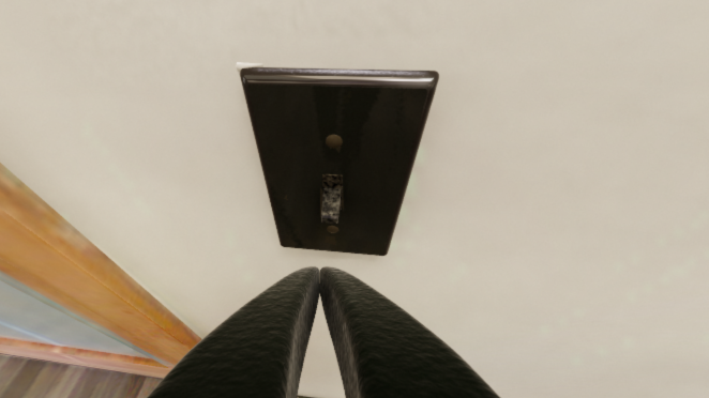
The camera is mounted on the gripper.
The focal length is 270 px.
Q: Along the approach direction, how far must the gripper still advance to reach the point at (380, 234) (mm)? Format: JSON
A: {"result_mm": 41}
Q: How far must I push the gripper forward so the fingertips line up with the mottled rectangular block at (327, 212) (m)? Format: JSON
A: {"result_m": 0.011}
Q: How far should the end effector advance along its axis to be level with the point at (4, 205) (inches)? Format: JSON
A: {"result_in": 1.8}
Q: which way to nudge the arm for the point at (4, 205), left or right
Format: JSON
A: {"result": "left"}
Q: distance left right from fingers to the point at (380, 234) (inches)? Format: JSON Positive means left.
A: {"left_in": -1.3}
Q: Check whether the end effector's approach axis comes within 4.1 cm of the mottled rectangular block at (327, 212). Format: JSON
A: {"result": true}
